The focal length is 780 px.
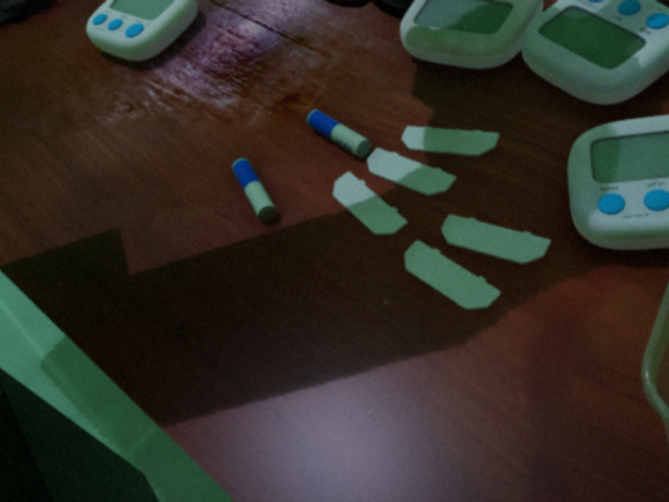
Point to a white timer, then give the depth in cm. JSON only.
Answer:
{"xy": [571, 37], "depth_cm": 40.0}

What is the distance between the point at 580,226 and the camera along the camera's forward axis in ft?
1.104

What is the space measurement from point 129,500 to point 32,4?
1.292ft

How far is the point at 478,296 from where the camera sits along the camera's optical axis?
1.133 feet

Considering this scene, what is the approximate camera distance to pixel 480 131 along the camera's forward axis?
405 mm

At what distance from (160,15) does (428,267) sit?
0.941 feet

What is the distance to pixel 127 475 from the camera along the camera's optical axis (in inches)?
24.69

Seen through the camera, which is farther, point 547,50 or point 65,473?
point 65,473

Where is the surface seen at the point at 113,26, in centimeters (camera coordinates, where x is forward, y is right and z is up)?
(53.7, -15.1, 15.3)

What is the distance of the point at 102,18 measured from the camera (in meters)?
0.548

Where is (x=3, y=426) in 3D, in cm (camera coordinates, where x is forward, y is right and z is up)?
(48.5, -20.4, -10.8)

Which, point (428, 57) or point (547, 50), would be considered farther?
point (428, 57)

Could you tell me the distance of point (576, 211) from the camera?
13.27 inches

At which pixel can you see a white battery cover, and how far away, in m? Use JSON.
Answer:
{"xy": [447, 143], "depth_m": 0.406}

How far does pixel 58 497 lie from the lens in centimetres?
45.6

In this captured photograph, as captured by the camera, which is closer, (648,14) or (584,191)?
(584,191)

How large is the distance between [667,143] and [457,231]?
100mm

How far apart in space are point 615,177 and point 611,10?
11.2 cm

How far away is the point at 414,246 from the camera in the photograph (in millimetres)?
373
